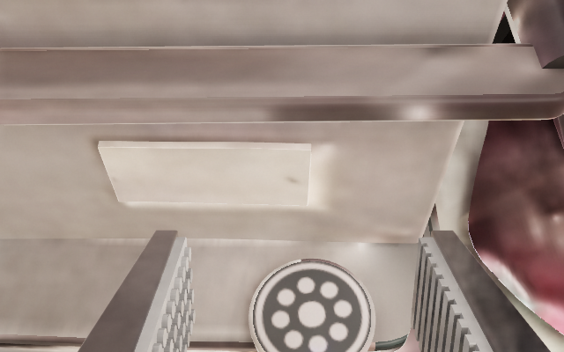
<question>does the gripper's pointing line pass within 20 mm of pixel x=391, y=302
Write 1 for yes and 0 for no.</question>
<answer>0</answer>
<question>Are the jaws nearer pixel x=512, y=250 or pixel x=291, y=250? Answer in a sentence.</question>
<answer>Pixel x=291, y=250 is nearer.</answer>
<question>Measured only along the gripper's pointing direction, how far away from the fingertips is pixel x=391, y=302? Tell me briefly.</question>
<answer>39 mm.</answer>
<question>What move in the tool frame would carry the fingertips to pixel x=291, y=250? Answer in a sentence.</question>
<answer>Move 2 mm left, 22 mm down and 54 mm forward.</answer>
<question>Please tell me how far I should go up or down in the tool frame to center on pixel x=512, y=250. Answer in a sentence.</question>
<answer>You'd move 19 mm down.</answer>
